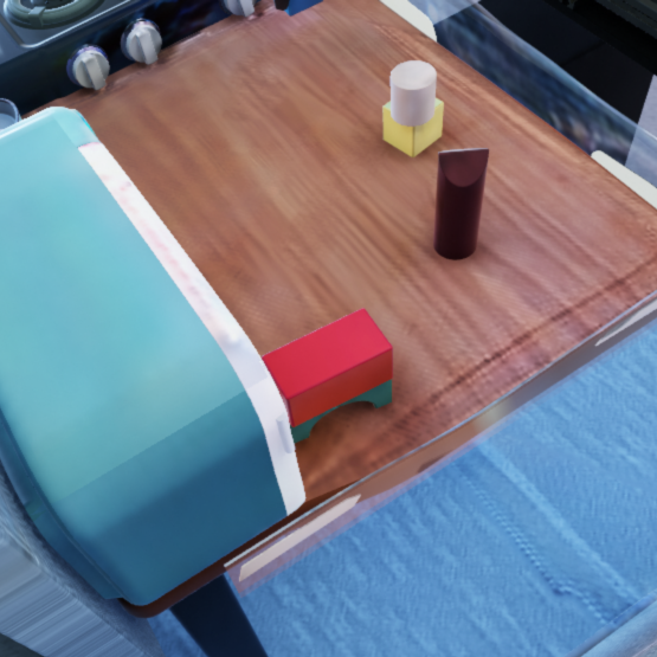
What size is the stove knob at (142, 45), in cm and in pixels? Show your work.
True span ≈ 2.9 cm
Opposite edges: (137, 61), (149, 26)
Span in the image = sqrt((149 - 137)^2 + (61 - 26)^2) = 37 px
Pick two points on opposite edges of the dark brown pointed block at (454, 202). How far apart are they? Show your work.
True span ≈ 2.6 cm
Opposite edges: (435, 201), (481, 204)
Span in the image = sqrt((481 - 435)^2 + (204 - 201)^2) = 46 px
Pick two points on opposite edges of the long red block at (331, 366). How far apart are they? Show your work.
True span ≈ 4.0 cm
Opposite edges: (314, 331), (348, 400)
Span in the image = sqrt((348 - 314)^2 + (400 - 331)^2) = 77 px
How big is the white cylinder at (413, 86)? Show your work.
True span ≈ 4.1 cm
Opposite edges: (413, 60), (413, 126)
Span in the image = 126 - 60 = 66 px
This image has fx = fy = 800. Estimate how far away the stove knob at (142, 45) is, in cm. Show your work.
Depth = focal length * true span / span in the image = 800 * 2.9 / 37 = 62.7 cm
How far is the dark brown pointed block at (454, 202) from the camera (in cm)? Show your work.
Depth = focal length * true span / span in the image = 800 * 2.6 / 46 = 45.2 cm
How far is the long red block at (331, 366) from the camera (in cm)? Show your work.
Depth = focal length * true span / span in the image = 800 * 4.0 / 77 = 41.6 cm
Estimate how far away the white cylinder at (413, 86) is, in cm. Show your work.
Depth = focal length * true span / span in the image = 800 * 4.1 / 66 = 49.7 cm
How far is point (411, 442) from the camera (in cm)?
43.3
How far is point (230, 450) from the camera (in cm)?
30.9
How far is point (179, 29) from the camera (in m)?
0.659
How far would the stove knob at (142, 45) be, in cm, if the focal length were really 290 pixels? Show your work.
Depth = focal length * true span / span in the image = 290 * 2.9 / 37 = 22.7 cm
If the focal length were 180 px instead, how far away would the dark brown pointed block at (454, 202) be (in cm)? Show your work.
Depth = focal length * true span / span in the image = 180 * 2.6 / 46 = 10.2 cm
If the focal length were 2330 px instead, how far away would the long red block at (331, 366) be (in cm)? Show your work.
Depth = focal length * true span / span in the image = 2330 * 4.0 / 77 = 121.0 cm
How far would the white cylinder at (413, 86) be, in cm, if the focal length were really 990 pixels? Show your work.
Depth = focal length * true span / span in the image = 990 * 4.1 / 66 = 61.5 cm
